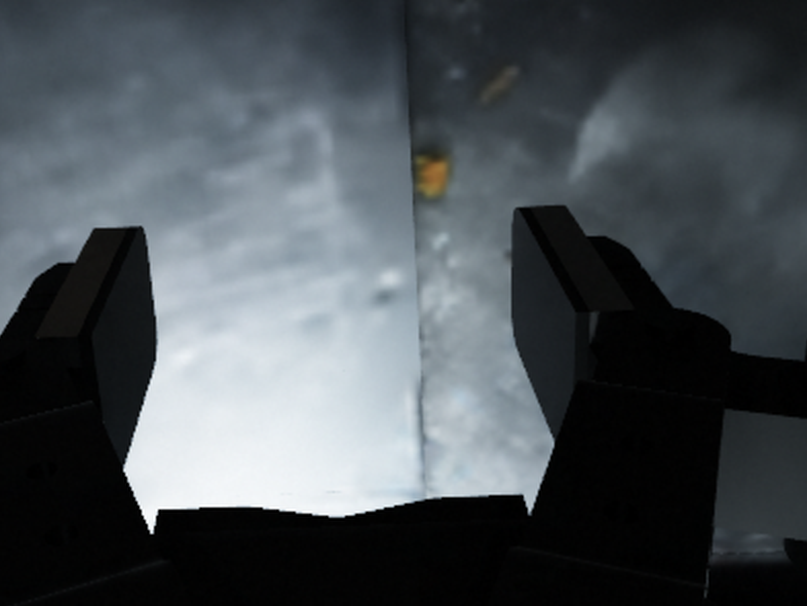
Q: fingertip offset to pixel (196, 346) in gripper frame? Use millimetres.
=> 40 left, 100 down and 171 forward
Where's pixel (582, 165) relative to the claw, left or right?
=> right
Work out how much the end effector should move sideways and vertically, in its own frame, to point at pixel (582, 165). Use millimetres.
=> 80 right and 38 down
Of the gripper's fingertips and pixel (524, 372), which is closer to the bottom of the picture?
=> pixel (524, 372)
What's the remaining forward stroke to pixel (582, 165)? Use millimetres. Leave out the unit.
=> 170
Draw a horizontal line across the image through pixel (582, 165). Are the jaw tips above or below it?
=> below
